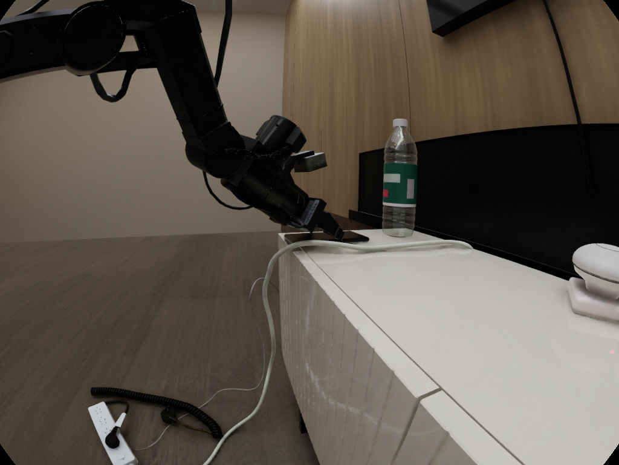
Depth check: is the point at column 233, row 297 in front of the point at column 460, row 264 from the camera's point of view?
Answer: nope
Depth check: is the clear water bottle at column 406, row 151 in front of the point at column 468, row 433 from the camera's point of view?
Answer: nope
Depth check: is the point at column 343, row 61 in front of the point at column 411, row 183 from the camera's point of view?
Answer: nope
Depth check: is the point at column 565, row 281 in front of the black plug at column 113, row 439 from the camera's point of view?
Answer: yep
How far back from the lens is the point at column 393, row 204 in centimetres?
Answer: 47.4 cm
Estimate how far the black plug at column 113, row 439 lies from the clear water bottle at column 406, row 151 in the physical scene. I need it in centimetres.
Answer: 84.3 cm
